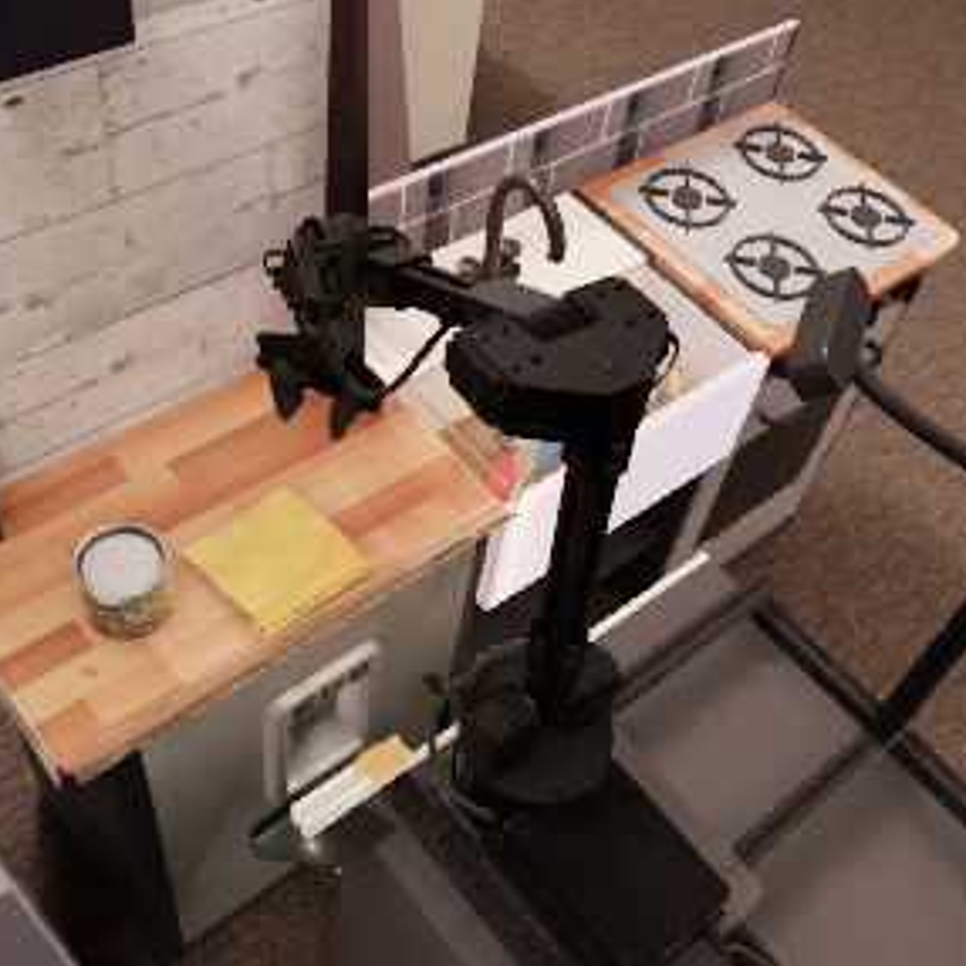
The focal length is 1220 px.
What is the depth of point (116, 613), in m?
0.842
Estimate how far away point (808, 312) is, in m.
0.636
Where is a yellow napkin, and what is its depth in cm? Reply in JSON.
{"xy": [282, 586], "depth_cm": 90.5}
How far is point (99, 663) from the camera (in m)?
0.858
